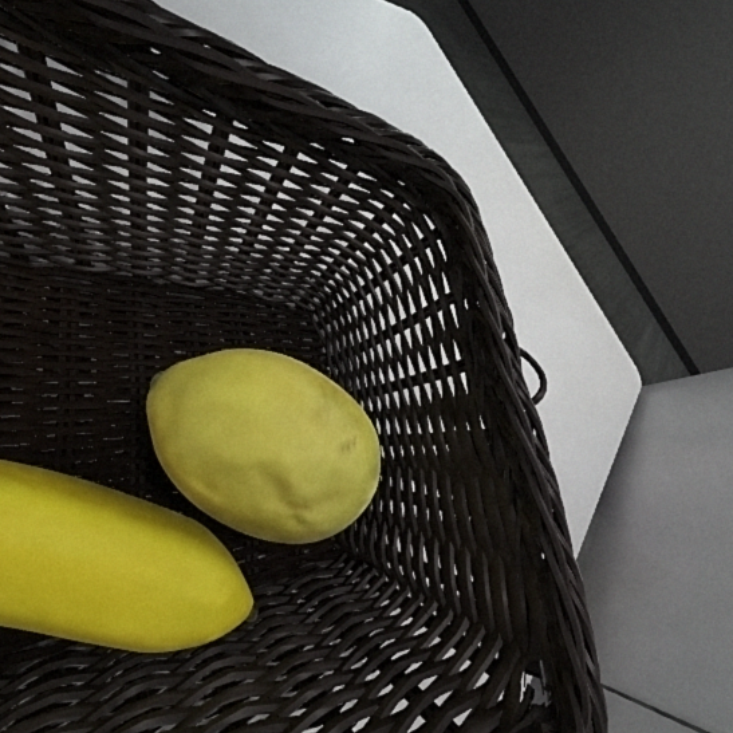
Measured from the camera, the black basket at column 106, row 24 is 6.6 cm away.
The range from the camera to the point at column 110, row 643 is 7.4 cm.
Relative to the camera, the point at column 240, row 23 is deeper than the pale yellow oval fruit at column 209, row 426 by 15.2 cm.
